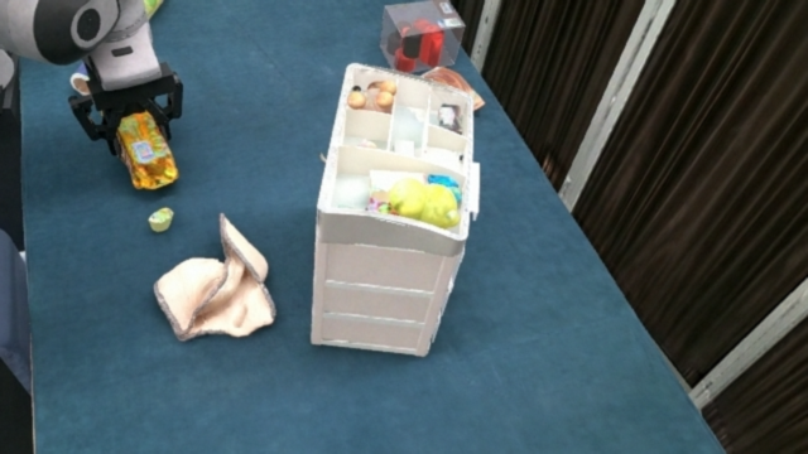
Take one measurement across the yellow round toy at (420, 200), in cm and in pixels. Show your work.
Physical size ≈ 6.4 cm
Edge pixels: (390, 191), (456, 211)
Apparent size = sqrt((456 - 390)^2 + (211 - 191)^2) = 69 px
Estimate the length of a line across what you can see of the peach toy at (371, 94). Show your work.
Physical size ≈ 4.5 cm
Edge pixels: (349, 91), (393, 98)
Apparent size = sqrt((393 - 349)^2 + (98 - 91)^2) = 45 px
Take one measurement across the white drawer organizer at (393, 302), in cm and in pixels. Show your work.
Physical size ≈ 31.3 cm
Edge pixels: (379, 350), (411, 74)
Apparent size = sqrt((411 - 379)^2 + (350 - 74)^2) = 278 px
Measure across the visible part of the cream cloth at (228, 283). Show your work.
Physical size ≈ 13.6 cm
Edge pixels: (175, 334), (261, 253)
Apparent size = sqrt((261 - 175)^2 + (334 - 253)^2) = 118 px
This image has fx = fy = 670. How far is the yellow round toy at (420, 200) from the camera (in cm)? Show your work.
Depth = focal length * physical size / apparent size = 670 * 6.4 / 69 = 62.1 cm
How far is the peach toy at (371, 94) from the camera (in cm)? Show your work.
Depth = focal length * physical size / apparent size = 670 * 4.5 / 45 = 67.0 cm
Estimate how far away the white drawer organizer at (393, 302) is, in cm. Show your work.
Depth = focal length * physical size / apparent size = 670 * 31.3 / 278 = 75.4 cm
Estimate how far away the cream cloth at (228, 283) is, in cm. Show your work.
Depth = focal length * physical size / apparent size = 670 * 13.6 / 118 = 77.2 cm
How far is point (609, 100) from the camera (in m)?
1.494
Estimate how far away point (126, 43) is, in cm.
73.7
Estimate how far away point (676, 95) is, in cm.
133.2
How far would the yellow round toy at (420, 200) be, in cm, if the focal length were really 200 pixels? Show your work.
Depth = focal length * physical size / apparent size = 200 * 6.4 / 69 = 18.6 cm
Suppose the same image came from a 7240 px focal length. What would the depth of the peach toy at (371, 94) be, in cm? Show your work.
Depth = focal length * physical size / apparent size = 7240 * 4.5 / 45 = 724.0 cm
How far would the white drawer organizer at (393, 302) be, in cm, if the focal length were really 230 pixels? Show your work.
Depth = focal length * physical size / apparent size = 230 * 31.3 / 278 = 25.9 cm
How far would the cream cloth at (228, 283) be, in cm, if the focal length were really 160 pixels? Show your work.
Depth = focal length * physical size / apparent size = 160 * 13.6 / 118 = 18.4 cm
